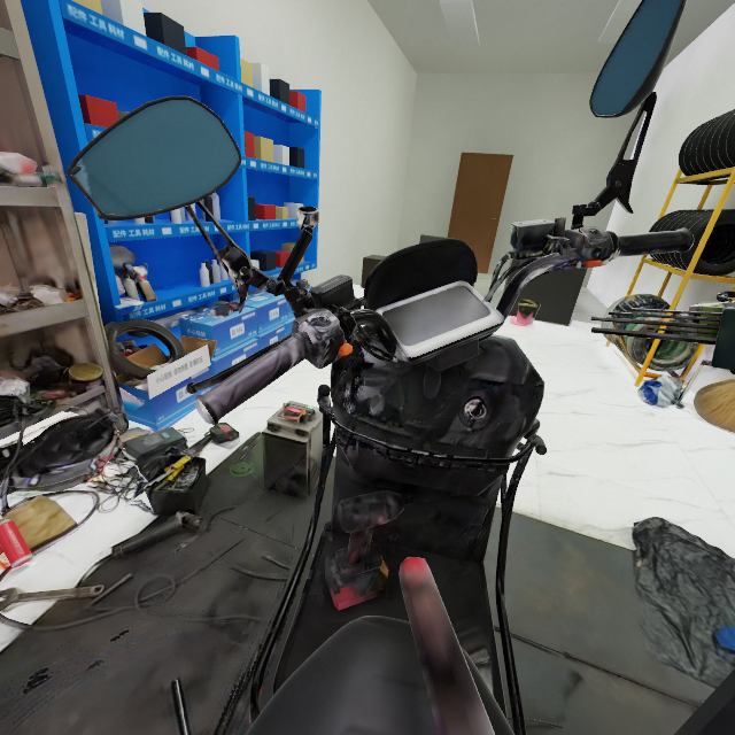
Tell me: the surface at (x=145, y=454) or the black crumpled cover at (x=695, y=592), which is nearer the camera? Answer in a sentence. Of the surface at (x=145, y=454) and the black crumpled cover at (x=695, y=592), nearest the camera position is the black crumpled cover at (x=695, y=592).
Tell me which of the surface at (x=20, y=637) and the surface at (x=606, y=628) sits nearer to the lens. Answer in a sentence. Of the two, the surface at (x=20, y=637) and the surface at (x=606, y=628), the one nearest the camera is the surface at (x=20, y=637).
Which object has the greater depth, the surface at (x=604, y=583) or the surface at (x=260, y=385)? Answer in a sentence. Comparing how far the surface at (x=604, y=583) and the surface at (x=260, y=385) are from the camera, the farther is the surface at (x=604, y=583).
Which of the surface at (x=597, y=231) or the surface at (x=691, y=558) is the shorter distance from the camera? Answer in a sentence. Checking the surface at (x=597, y=231) against the surface at (x=691, y=558), the one with less depth is the surface at (x=597, y=231).
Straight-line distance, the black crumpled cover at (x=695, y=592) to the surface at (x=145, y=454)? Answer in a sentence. The segment joining the black crumpled cover at (x=695, y=592) and the surface at (x=145, y=454) has a length of 215.9 cm.
